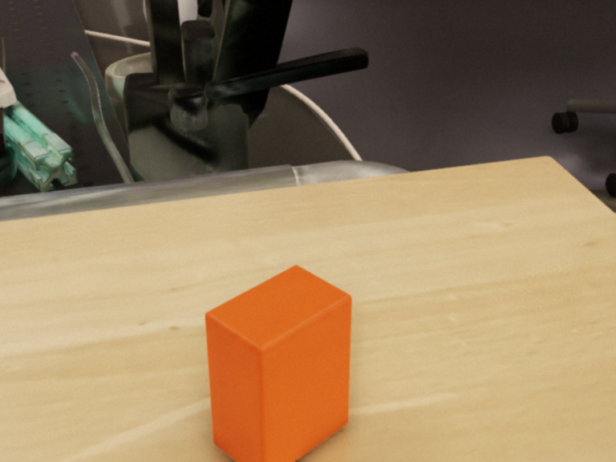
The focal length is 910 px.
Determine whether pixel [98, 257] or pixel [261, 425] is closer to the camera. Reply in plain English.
The nearer one is pixel [261, 425].

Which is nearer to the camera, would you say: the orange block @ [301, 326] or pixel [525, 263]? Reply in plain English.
The orange block @ [301, 326] is the nearer one.

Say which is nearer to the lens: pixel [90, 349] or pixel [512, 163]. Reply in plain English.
That would be pixel [90, 349].

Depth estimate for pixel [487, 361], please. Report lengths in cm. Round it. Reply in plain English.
24cm or so.

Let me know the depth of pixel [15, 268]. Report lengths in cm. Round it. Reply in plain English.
The depth is 28cm.

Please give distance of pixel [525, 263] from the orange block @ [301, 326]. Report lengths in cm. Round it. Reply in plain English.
Best guess: 11cm.

